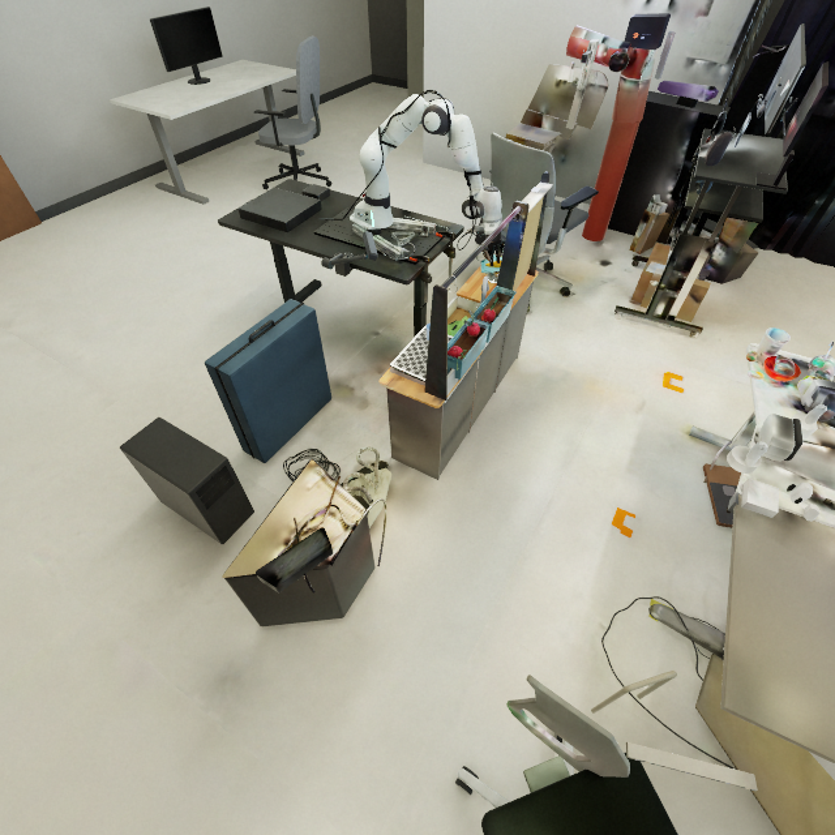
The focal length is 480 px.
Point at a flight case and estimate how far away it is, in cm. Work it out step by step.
Position in the image: (285, 372)
Edges: (228, 416), (322, 348)
Size in the image = √((322 - 228)² + (416 - 348)²) = 116 px
True size ≈ 55.4 cm
Distance = focal length · true size / size in the image = 480 · 55.4 / 116 = 229.2 cm
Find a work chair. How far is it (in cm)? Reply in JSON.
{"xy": [596, 745], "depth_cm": 108.3}
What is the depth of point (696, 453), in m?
2.456
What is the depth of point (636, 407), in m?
2.666
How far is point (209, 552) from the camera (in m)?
2.092
